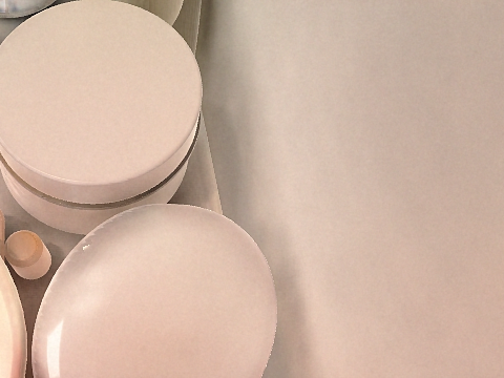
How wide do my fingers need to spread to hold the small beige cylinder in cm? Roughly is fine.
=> about 1 cm
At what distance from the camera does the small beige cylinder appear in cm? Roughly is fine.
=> about 23 cm
